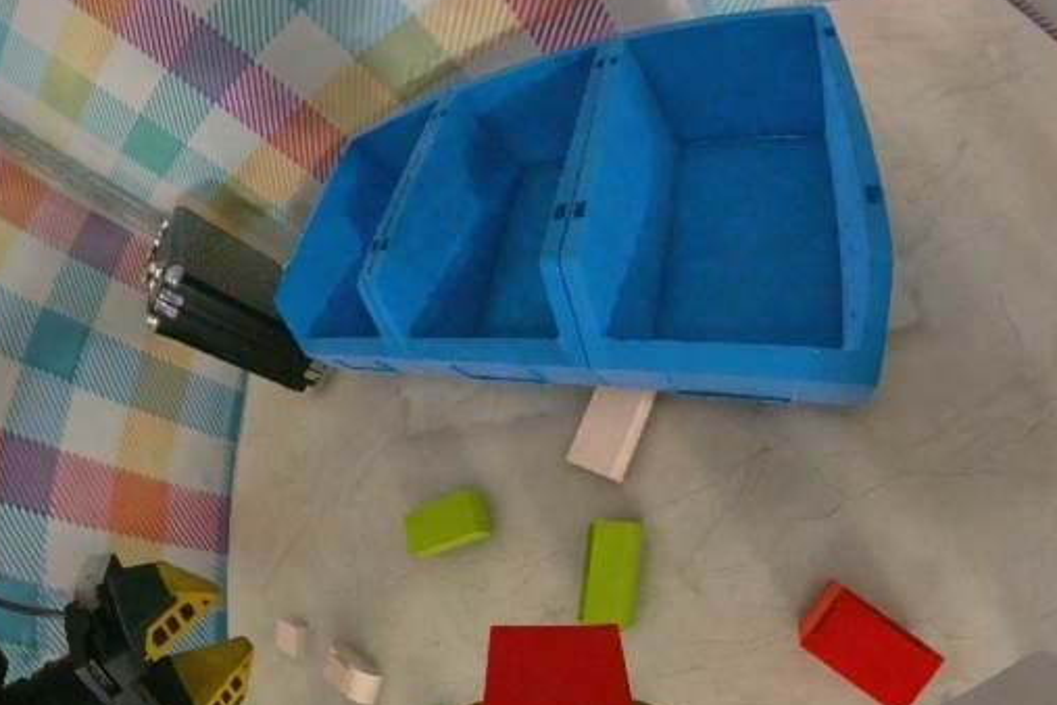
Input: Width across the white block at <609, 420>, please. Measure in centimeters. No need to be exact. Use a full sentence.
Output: The physical width of the white block at <609, 420> comes out to 4 cm.
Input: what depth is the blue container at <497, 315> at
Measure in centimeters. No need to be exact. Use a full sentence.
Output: Along the camera's viewing axis, the blue container at <497, 315> is 38 cm out.
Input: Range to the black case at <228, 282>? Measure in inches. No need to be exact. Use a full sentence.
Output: From the viewpoint of this photo, the black case at <228, 282> is 15 in away.
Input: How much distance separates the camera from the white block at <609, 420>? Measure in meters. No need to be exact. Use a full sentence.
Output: In camera coordinates, the white block at <609, 420> has a depth of 0.28 m.
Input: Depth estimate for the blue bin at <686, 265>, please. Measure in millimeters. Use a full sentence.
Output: The depth of the blue bin at <686, 265> is 310 mm.
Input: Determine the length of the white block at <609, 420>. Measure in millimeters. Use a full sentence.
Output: The overall length of the white block at <609, 420> works out to 53 mm.
